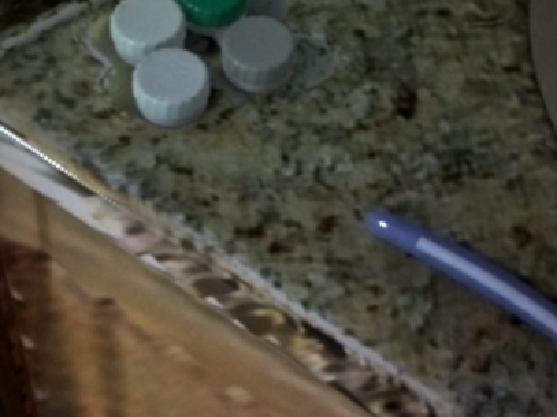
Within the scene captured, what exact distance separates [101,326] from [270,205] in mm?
188

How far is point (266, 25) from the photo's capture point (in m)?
0.645

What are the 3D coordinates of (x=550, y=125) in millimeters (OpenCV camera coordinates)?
(117, -36, 641)

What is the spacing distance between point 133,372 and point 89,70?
19.9 centimetres

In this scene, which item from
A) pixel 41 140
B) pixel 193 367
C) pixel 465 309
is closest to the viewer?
pixel 465 309

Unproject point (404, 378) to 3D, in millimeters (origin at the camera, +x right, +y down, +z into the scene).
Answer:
(48, 65, 570)

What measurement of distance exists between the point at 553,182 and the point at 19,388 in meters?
0.438

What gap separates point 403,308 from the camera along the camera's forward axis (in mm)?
587

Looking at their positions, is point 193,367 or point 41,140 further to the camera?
point 193,367

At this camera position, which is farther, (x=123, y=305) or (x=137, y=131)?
(x=123, y=305)

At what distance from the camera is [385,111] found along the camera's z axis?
2.107 ft

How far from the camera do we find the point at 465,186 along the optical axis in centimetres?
62.1

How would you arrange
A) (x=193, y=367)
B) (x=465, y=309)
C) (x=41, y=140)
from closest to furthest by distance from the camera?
(x=465, y=309) < (x=41, y=140) < (x=193, y=367)

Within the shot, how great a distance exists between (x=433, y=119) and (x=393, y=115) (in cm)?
1.7

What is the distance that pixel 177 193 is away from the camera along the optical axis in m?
0.615

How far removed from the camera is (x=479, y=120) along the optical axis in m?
0.641

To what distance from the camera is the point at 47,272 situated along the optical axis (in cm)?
76.5

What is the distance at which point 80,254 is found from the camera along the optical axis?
0.722m

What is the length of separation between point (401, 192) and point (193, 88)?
0.318 ft

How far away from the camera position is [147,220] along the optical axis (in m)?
0.607

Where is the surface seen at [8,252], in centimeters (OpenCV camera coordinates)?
(-14.0, 2.3, 78.0)
